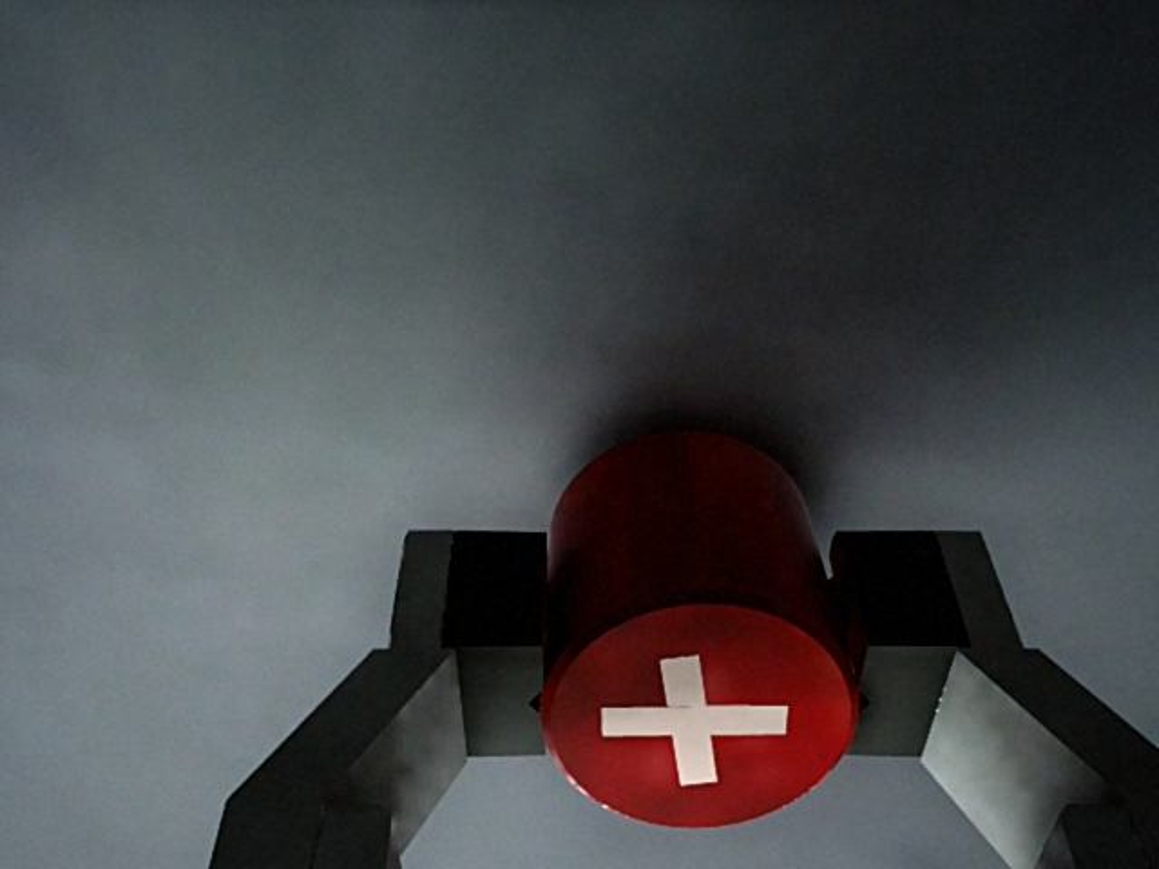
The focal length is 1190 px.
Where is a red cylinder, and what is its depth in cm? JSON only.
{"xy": [732, 625], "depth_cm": 10.9}
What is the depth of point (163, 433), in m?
0.141
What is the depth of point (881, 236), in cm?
12.9
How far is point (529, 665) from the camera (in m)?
0.112
